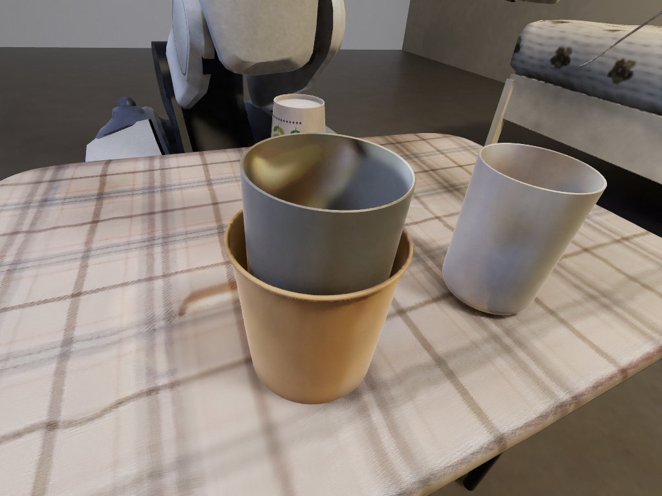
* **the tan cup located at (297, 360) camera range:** 17 centimeters.
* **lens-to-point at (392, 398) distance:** 20 centimeters.
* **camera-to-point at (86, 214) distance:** 33 centimeters.
